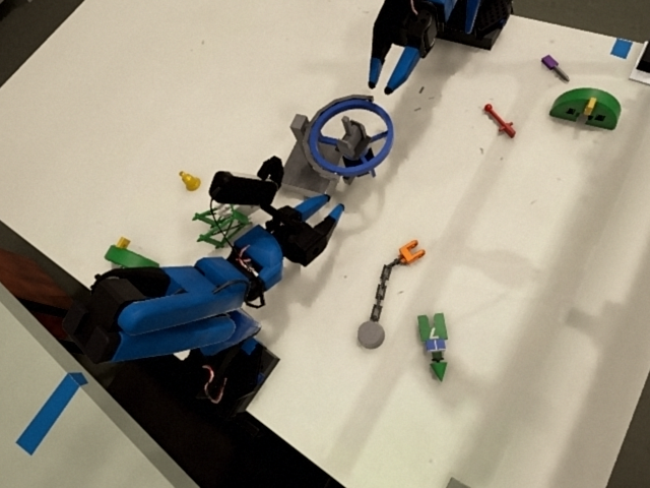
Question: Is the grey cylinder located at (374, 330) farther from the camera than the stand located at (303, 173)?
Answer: Nope.

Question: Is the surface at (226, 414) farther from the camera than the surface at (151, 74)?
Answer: Nope.

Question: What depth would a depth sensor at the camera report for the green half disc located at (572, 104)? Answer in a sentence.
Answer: It's about 509 mm away.

